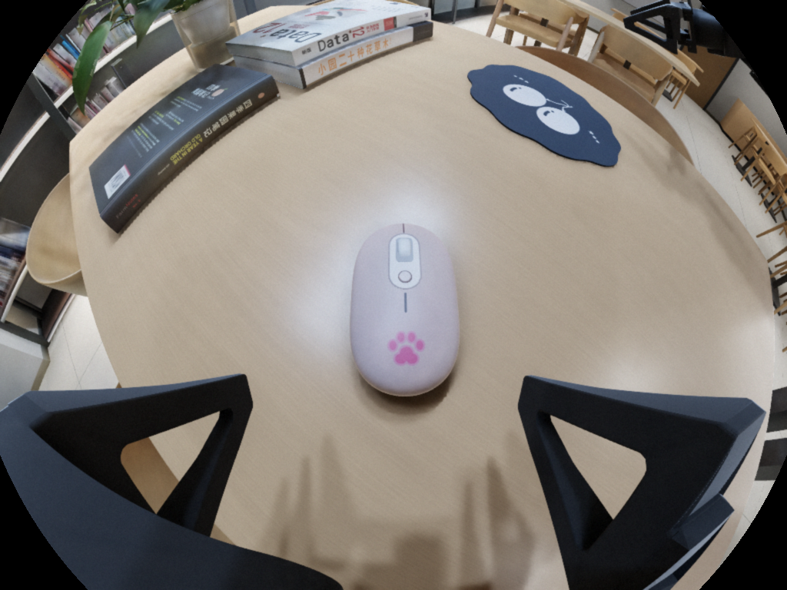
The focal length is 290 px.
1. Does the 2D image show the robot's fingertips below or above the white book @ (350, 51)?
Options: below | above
below
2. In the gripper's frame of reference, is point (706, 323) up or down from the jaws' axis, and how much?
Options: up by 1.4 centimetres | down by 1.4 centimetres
down by 1.4 centimetres
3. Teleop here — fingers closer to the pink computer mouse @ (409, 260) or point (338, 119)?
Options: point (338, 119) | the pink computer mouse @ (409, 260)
the pink computer mouse @ (409, 260)
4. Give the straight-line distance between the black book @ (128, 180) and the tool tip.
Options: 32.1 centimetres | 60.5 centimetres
32.1 centimetres
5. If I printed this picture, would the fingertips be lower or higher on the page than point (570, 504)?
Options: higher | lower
higher
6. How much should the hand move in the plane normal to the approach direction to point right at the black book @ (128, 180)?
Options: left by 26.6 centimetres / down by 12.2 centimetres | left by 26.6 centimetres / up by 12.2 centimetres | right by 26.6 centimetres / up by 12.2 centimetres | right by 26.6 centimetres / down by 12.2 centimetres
left by 26.6 centimetres / up by 12.2 centimetres
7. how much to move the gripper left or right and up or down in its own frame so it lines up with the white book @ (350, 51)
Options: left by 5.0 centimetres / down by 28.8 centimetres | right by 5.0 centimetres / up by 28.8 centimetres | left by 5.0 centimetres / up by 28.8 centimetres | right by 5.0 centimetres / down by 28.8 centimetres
left by 5.0 centimetres / up by 28.8 centimetres
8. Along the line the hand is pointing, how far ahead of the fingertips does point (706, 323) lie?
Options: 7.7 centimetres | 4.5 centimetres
7.7 centimetres
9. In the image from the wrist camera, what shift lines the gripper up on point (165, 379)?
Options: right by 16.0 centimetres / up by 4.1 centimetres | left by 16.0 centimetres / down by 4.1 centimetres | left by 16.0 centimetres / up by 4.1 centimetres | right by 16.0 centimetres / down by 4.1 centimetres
left by 16.0 centimetres / down by 4.1 centimetres
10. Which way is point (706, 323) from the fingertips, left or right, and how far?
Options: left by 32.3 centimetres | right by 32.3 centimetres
right by 32.3 centimetres
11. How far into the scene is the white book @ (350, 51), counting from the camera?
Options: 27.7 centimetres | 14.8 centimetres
27.7 centimetres
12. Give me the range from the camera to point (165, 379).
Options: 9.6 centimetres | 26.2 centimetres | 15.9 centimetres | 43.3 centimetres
15.9 centimetres
